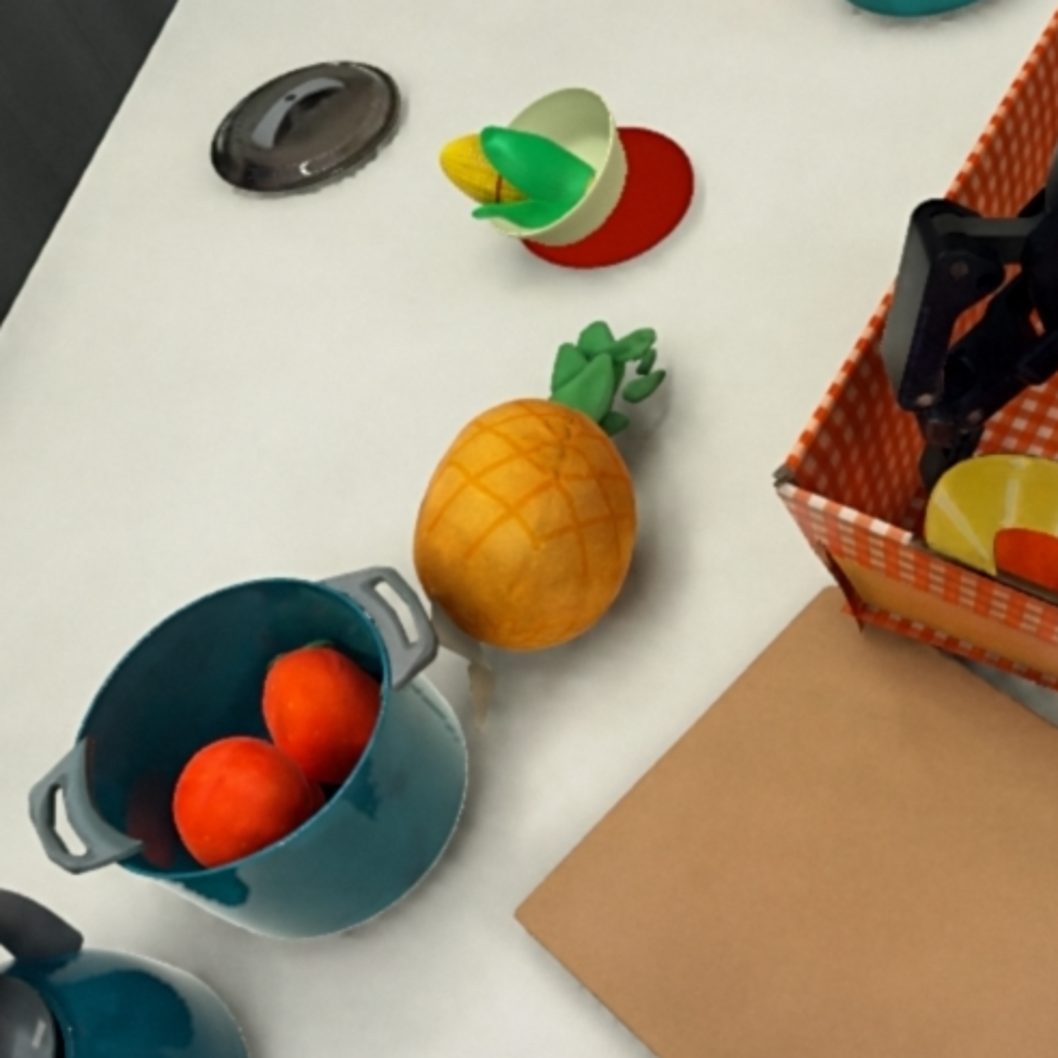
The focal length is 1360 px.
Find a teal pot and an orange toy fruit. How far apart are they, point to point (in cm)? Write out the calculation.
Teal pot: at (115, 789), depth ≈ 48.7 cm
Orange toy fruit: at (554, 470), depth ≈ 50.4 cm
Offset across the image ≈ 19.5 cm
Depth offset = 50.4 - 48.7 = 1.7 cm
Straight-line distance = sqrt(offset across the image^2 + depth offset^2) = sqrt(19.5^2 + 1.7^2) = 19.6 cm
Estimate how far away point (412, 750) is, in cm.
47.0
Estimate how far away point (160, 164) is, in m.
0.808
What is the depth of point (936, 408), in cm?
41.9
